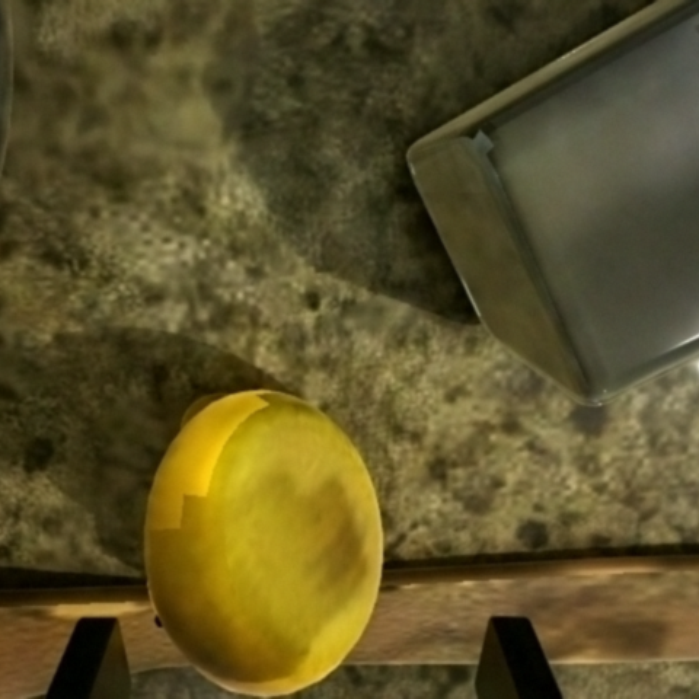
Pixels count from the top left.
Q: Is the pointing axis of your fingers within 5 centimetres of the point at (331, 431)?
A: Yes
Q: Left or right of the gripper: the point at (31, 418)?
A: Left
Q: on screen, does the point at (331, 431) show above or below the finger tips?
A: Above
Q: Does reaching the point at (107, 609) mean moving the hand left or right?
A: Left
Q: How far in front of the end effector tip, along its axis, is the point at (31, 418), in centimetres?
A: Roughly 5.0 centimetres
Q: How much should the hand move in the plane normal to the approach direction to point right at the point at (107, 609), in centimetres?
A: Left 5.7 centimetres and down 3.7 centimetres
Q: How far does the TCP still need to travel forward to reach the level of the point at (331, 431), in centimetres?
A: Roughly 3.3 centimetres
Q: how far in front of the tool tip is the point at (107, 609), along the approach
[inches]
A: Roughly 1.3 inches
